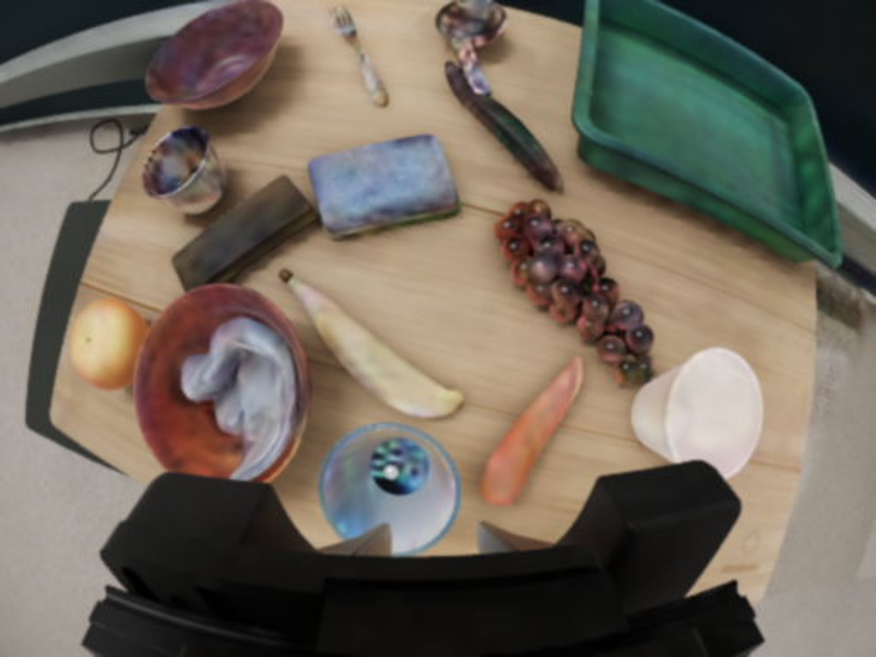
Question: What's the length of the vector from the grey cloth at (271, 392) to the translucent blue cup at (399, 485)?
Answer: 117 millimetres.

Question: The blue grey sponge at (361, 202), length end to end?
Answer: 112 millimetres.

